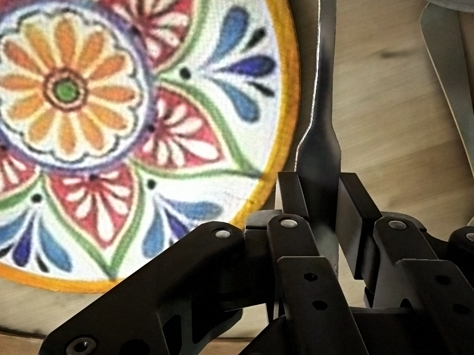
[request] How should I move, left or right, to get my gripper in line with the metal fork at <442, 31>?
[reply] Right
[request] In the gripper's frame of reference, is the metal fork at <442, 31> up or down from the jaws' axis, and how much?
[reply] Up by 48 millimetres
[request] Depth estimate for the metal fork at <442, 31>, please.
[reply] Around 248 millimetres
